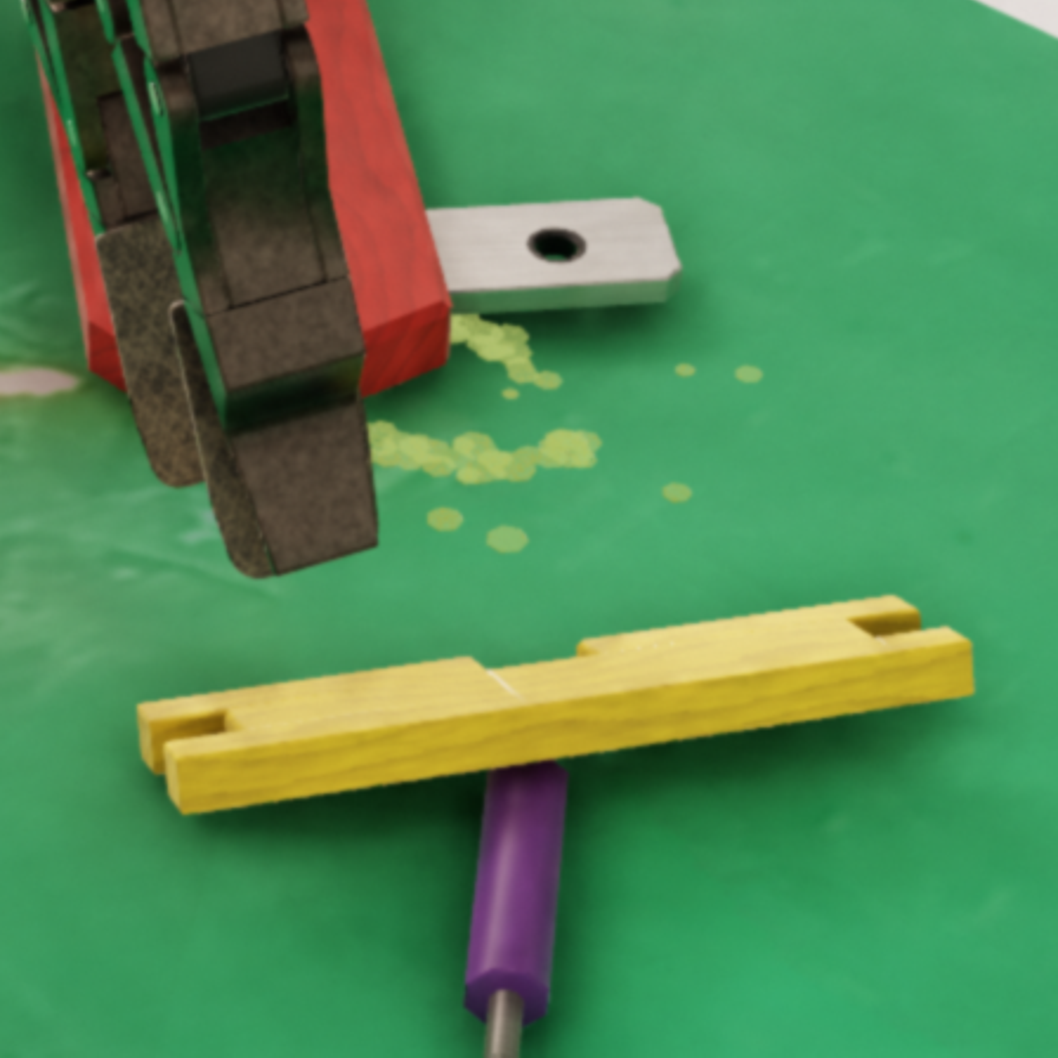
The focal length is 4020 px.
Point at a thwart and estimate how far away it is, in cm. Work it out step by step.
Position in the image: (338, 749)
Edges: (144, 761), (970, 642)
Apparent size = √((970 − 144)² + (761 − 642)²) = 835 px
Physical size ≈ 11.5 cm
Distance from the camera = focal length × physical size / apparent size = 4020 × 11.5 / 835 = 55.4 cm
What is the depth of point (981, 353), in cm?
64.5
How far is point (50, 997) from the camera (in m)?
0.521
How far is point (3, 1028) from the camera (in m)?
0.517
